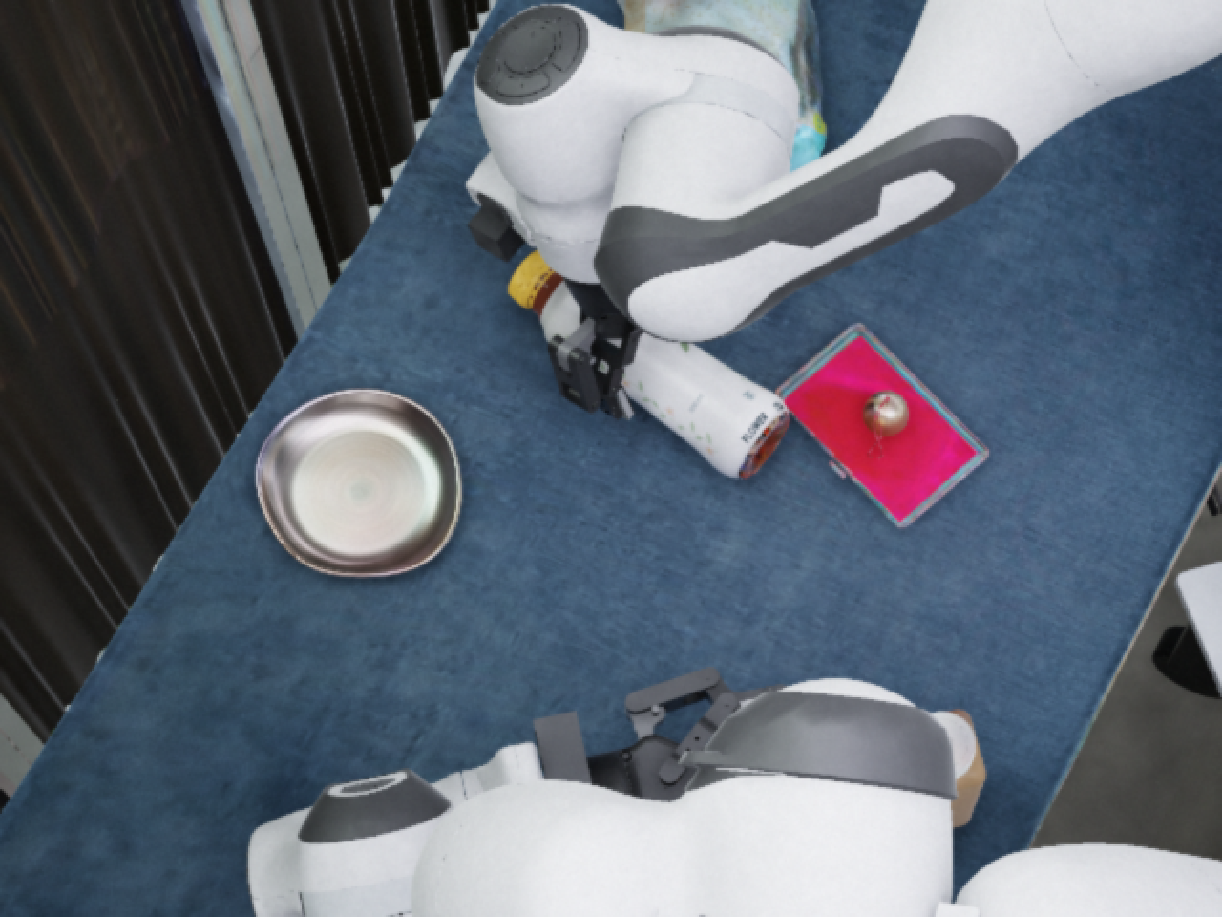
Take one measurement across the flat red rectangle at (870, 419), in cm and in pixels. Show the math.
True span ≈ 13.0 cm
Edges: (810, 359), (945, 493)
Apparent span = √((945 - 810)² + (493 - 359)²) = 190 px
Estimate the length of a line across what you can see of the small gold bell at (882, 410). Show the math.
True span ≈ 3.1 cm
Edges: (870, 396), (901, 431)
Apparent span = √((901 - 870)² + (431 - 396)²) = 47 px
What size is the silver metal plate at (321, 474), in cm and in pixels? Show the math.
True span ≈ 13.8 cm
Edges: (255, 482), (461, 482)
Apparent span = 461 - 255 = 206 px
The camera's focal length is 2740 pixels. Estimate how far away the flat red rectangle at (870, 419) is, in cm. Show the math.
Depth = focal length · true span / apparent span = 2740 · 13.0 / 190 = 187.5 cm
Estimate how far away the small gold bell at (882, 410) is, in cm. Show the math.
Depth = focal length · true span / apparent span = 2740 · 3.1 / 47 = 180.7 cm
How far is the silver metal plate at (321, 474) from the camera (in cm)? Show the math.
Depth = focal length · true span / apparent span = 2740 · 13.8 / 206 = 183.6 cm
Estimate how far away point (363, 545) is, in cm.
182.1
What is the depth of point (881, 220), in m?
1.440
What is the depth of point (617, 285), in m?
1.507
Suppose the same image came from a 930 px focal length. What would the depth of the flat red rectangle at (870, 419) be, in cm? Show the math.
Depth = focal length · true span / apparent span = 930 · 13.0 / 190 = 63.6 cm
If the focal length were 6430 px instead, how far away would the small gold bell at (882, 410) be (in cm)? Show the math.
Depth = focal length · true span / apparent span = 6430 · 3.1 / 47 = 424.1 cm
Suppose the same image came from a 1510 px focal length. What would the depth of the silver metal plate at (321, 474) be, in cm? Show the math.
Depth = focal length · true span / apparent span = 1510 · 13.8 / 206 = 101.2 cm
